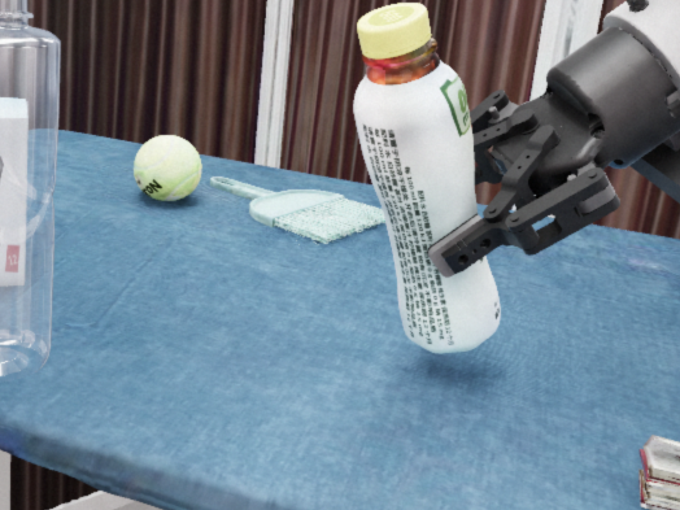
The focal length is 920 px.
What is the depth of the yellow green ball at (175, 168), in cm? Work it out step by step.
Actual size ≈ 6.6 cm
Opposite edges: (133, 168), (202, 168)
Size in pixels = 202 − 133 = 69 px
Distance = focal length × actual size / size in pixels = 920 × 6.6 / 69 = 88.0 cm
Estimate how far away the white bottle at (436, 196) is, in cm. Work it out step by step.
Actual size ≈ 5.5 cm
Opposite edges: (381, 208), (474, 189)
Size in pixels = √((474 − 381)² + (208 − 189)²) = 95 px
Distance = focal length × actual size / size in pixels = 920 × 5.5 / 95 = 53.3 cm
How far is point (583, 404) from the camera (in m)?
0.58
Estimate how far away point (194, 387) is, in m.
0.56
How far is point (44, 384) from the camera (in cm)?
54.7
